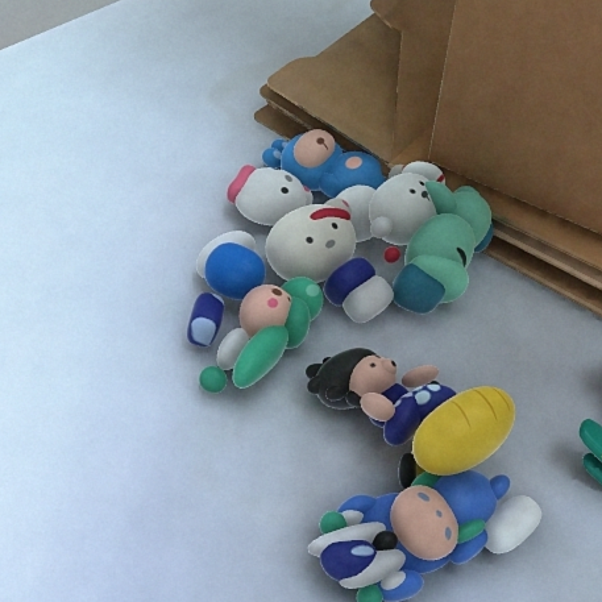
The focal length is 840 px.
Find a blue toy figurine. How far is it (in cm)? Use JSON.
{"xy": [368, 532], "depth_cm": 28.0}
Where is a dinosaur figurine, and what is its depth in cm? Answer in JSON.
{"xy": [432, 260], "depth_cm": 35.7}
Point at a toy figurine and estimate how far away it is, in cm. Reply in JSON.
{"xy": [281, 327], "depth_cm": 34.1}
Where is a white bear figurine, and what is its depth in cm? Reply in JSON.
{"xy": [366, 210], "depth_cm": 39.2}
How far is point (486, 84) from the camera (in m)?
0.362
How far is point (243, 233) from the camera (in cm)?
38.1
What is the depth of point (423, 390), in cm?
30.3
